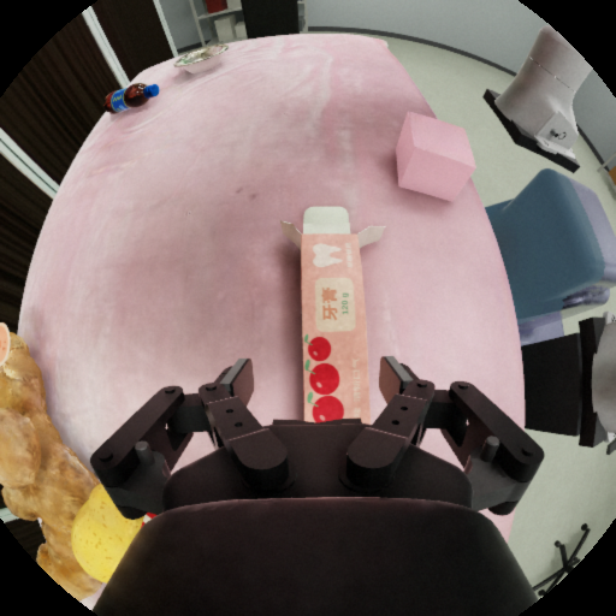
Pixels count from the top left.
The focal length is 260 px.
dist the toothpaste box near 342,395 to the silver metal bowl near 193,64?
Approx. 0.660 m

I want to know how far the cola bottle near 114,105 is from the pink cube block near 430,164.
Approx. 0.608 m

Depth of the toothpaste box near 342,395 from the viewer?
Approx. 0.167 m

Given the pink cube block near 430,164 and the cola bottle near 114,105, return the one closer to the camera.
The pink cube block

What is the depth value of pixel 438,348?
Approx. 0.208 m

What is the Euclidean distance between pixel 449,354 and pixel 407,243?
Approx. 0.113 m

